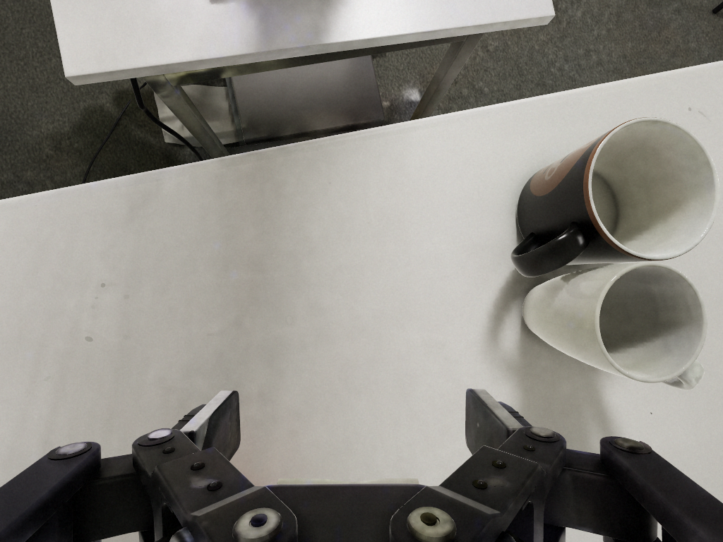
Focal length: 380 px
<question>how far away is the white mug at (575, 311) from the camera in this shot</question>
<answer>The camera is 0.235 m from the white mug at (575, 311).</answer>
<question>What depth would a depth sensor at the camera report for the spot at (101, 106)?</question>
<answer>I'd say 1.143 m.</answer>
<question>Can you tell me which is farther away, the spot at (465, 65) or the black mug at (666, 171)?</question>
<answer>Probably the spot at (465, 65).</answer>
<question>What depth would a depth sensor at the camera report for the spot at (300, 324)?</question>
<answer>Maybe 0.301 m.</answer>
